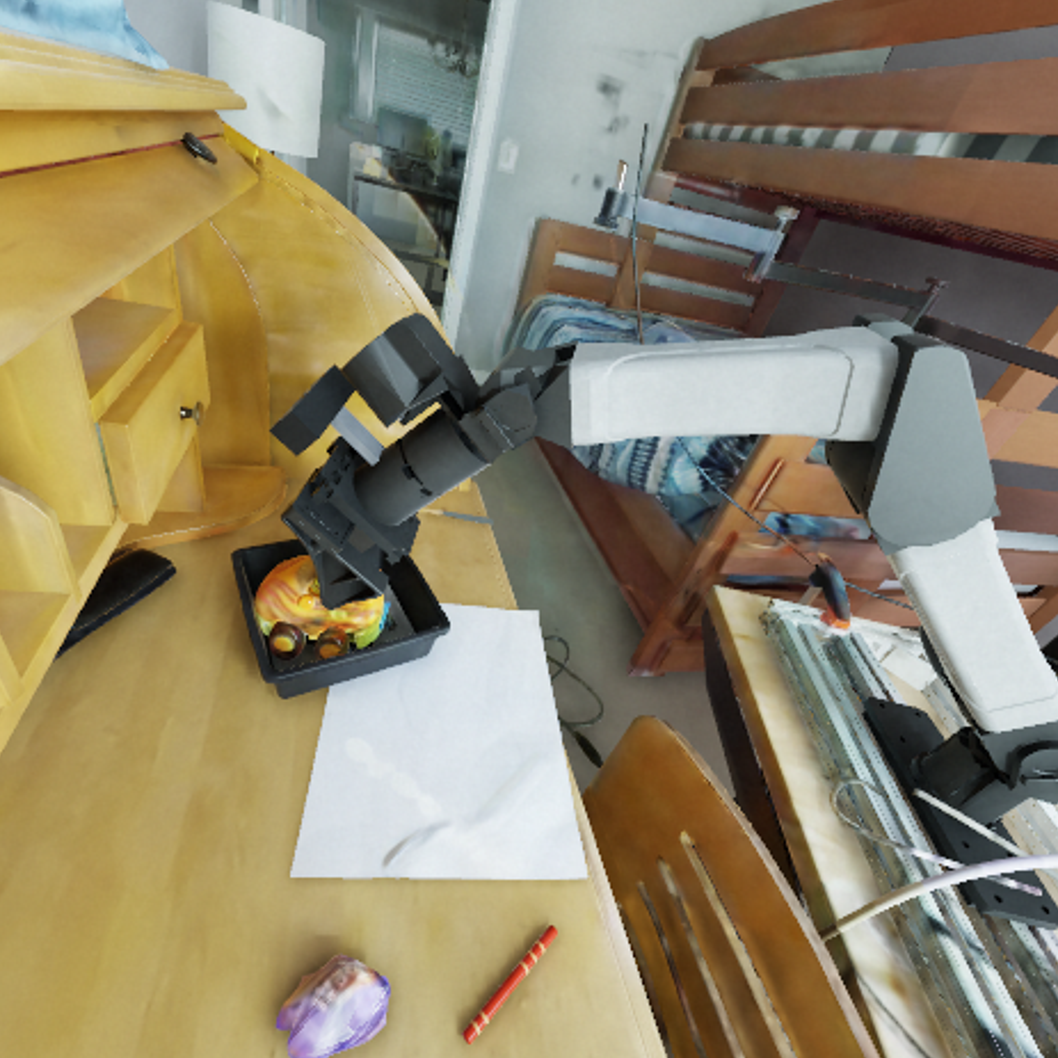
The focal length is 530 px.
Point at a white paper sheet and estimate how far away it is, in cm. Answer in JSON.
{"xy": [485, 789], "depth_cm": 44.0}
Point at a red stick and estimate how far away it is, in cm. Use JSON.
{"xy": [547, 940], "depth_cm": 36.2}
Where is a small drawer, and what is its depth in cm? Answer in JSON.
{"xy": [177, 410], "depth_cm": 44.0}
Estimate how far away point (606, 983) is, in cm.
35.6
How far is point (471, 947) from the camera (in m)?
0.355
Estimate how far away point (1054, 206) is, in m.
1.151
